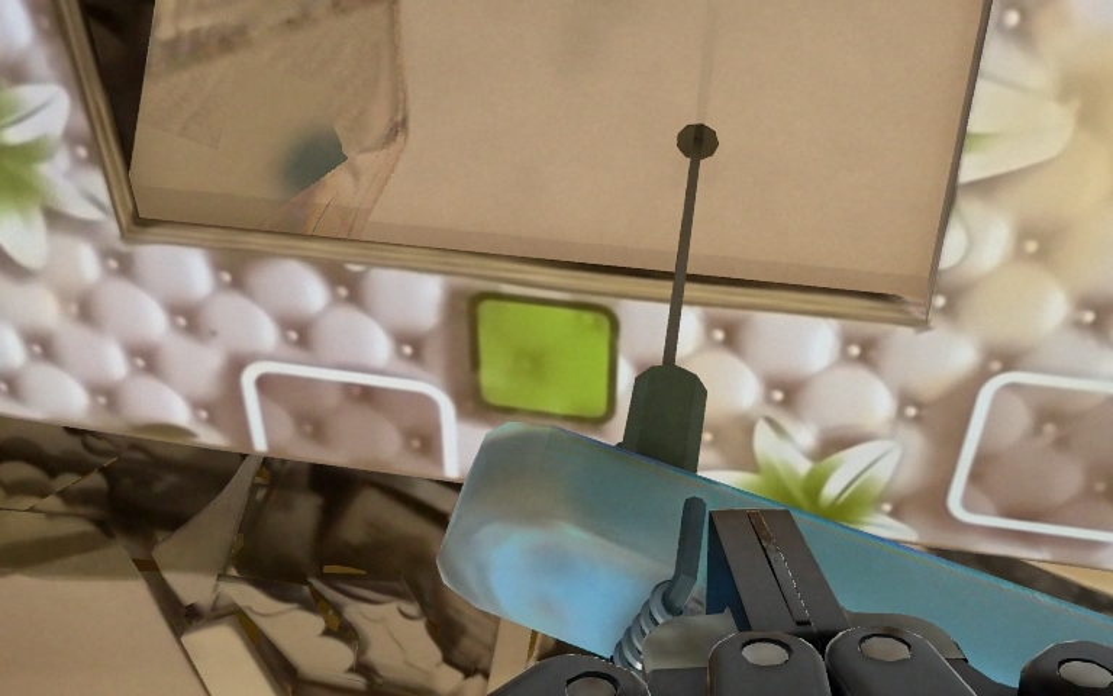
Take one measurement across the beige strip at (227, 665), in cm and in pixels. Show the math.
Physical size ≈ 5.9 cm
Opposite edges: (203, 681), (255, 649)
Apparent size = √((255 - 203)² + (681 - 649)²) = 61 px
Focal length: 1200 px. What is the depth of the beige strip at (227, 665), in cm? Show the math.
Distance from the camera = focal length · physical size / apparent size = 1200 · 5.9 / 61 = 116.1 cm
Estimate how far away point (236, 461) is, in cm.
120.9
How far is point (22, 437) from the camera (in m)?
1.09
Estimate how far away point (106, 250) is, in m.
0.53
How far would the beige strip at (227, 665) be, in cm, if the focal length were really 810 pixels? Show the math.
Distance from the camera = focal length · physical size / apparent size = 810 · 5.9 / 61 = 78.3 cm
